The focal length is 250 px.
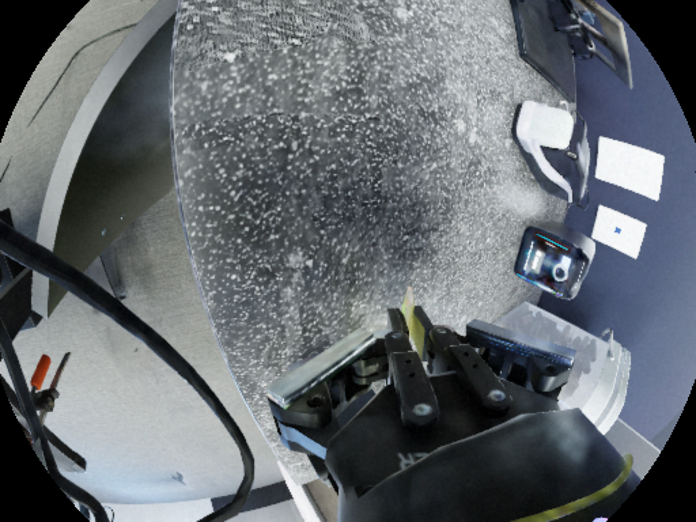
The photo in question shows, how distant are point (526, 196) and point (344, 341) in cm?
30.2

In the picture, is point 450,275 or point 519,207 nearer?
point 450,275

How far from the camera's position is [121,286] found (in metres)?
0.746

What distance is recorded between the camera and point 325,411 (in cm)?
7.2

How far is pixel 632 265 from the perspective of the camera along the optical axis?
26.1 cm

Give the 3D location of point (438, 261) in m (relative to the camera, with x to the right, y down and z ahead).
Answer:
(0.079, 0.001, 0.212)

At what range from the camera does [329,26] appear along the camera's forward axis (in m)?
0.097

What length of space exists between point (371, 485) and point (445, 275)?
205 millimetres

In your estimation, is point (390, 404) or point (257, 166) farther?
point (257, 166)

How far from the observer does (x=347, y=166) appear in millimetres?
139

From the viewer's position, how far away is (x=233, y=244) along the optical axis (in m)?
0.125

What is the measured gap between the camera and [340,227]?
0.153m

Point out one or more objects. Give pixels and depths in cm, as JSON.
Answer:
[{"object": "yellow pencil", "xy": [405, 309], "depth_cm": 15.2}]

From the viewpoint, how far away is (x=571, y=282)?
0.230 m

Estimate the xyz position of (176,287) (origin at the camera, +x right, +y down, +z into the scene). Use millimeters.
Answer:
(-714, 110, 879)

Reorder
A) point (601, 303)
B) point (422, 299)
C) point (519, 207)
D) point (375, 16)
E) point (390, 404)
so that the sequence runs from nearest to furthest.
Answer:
point (390, 404) < point (375, 16) < point (422, 299) < point (519, 207) < point (601, 303)

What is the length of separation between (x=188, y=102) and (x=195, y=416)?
171.8 centimetres

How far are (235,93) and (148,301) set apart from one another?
110.9cm
